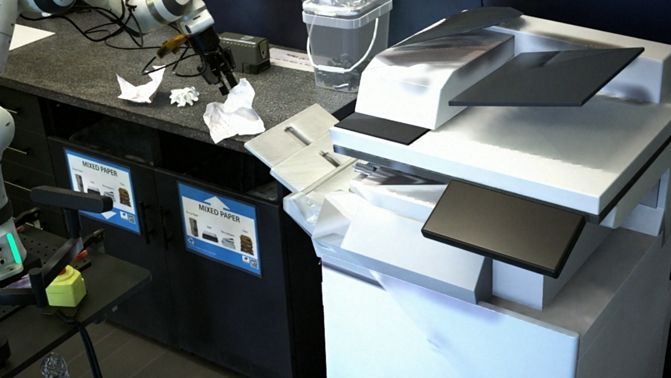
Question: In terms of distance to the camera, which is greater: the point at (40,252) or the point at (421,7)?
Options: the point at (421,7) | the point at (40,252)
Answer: the point at (421,7)

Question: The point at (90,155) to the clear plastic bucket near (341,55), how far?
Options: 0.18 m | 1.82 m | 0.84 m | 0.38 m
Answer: 0.84 m

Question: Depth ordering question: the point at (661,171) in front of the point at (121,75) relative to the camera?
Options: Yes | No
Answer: Yes

